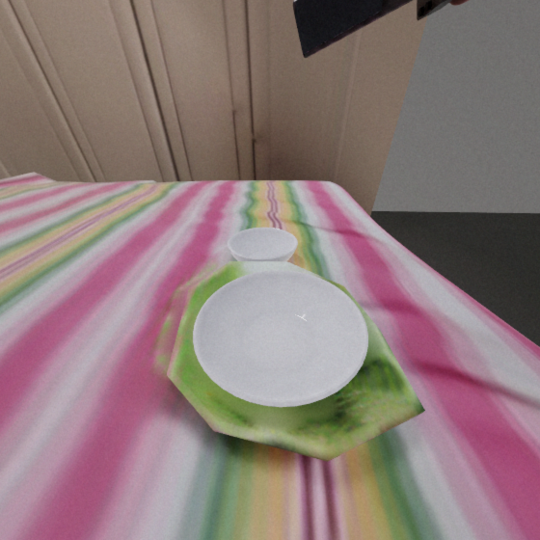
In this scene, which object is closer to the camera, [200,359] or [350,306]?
[200,359]

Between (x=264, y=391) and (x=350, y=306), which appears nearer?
(x=264, y=391)

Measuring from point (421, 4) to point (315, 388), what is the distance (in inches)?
8.80

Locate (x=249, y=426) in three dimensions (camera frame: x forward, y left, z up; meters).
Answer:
(0.063, 0.007, -0.051)

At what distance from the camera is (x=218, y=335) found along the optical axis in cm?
10.0

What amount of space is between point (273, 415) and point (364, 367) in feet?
0.14

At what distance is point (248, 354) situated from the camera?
0.323ft

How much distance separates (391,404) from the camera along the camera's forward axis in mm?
69

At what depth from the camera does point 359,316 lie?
3.76 inches

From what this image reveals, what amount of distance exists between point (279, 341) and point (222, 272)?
0.193ft

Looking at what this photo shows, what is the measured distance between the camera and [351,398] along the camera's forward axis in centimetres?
7.7

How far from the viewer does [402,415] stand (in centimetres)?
6.4

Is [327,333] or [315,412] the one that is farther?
[327,333]

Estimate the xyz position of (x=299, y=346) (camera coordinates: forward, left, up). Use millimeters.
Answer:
(102, -15, -40)

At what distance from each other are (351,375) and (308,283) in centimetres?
6.0

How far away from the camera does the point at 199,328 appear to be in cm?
9.2

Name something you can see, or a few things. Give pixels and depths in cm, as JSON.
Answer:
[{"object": "white dish", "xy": [261, 237], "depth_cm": 19.5}]

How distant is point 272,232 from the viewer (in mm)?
193
